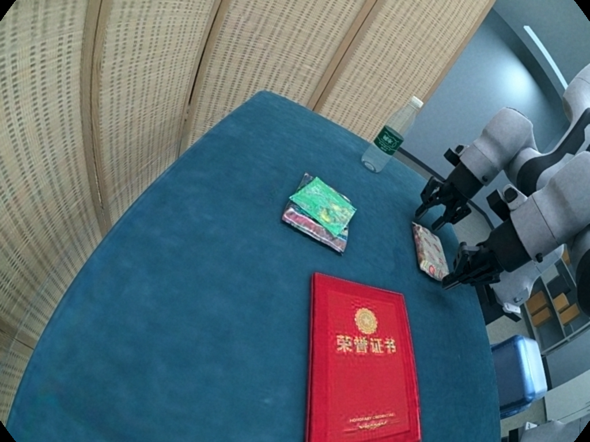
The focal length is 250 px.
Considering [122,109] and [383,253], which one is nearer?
[383,253]

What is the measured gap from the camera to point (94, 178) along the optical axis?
0.52 metres

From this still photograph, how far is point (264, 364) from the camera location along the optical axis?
207 mm

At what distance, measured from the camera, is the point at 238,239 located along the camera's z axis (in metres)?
0.29

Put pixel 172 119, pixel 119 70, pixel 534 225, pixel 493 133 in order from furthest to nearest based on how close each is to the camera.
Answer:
1. pixel 172 119
2. pixel 119 70
3. pixel 493 133
4. pixel 534 225

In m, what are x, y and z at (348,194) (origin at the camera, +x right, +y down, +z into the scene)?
(0.106, -0.053, 0.479)

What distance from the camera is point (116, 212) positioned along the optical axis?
71.1 cm

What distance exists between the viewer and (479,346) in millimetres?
350

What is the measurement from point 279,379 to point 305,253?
168mm

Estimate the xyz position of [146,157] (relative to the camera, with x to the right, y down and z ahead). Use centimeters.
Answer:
(-54.1, -23.0, 76.3)

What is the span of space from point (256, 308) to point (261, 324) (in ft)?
0.06

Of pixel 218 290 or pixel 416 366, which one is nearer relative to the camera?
pixel 218 290

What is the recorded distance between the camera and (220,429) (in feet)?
0.48

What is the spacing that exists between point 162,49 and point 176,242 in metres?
0.62

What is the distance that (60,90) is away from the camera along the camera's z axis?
26.7 centimetres

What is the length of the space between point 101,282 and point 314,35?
37.30 inches

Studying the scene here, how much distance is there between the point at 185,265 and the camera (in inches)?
9.44
